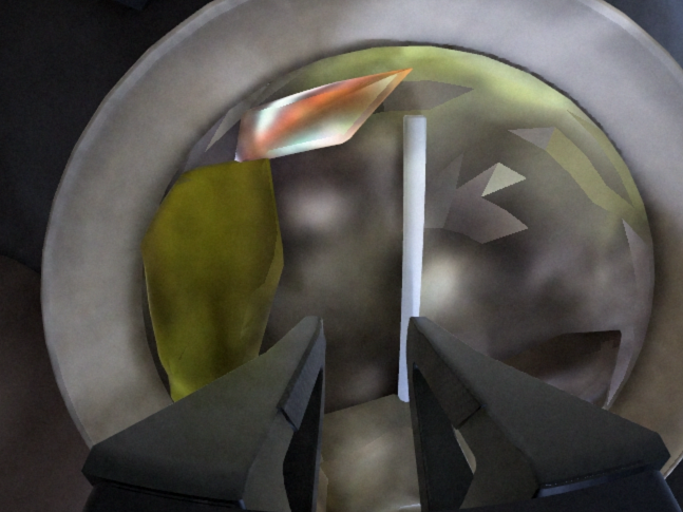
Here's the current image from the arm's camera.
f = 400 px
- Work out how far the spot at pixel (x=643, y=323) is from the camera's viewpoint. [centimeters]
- roughly 11.6 cm
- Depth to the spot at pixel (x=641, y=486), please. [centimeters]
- roughly 3.0 cm
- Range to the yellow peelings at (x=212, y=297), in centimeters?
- roughly 10.7 cm
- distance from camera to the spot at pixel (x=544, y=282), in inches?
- roughly 4.5 in
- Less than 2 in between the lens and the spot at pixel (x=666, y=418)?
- no
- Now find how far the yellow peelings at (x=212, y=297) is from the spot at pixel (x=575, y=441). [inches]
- roughly 3.7 in
